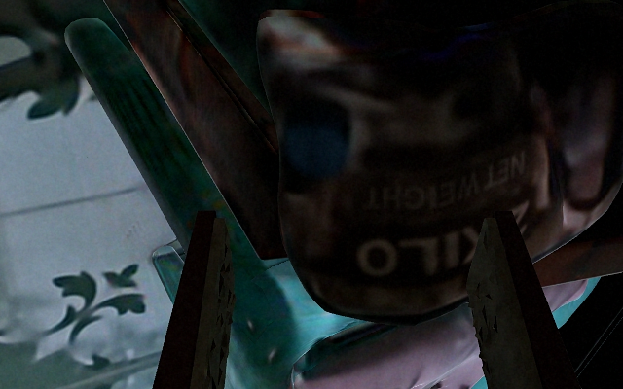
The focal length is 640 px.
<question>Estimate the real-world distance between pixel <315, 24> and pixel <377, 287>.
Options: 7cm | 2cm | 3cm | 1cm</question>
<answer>7cm</answer>
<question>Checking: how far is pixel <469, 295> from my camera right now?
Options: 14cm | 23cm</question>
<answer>14cm</answer>
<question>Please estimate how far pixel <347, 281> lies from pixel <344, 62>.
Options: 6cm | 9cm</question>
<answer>6cm</answer>
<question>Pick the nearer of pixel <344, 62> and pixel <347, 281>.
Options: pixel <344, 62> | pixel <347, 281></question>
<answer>pixel <344, 62></answer>
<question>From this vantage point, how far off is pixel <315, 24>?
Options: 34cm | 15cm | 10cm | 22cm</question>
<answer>15cm</answer>
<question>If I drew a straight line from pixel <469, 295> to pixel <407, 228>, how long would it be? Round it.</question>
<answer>3cm</answer>
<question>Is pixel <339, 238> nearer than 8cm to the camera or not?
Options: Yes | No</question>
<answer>No</answer>
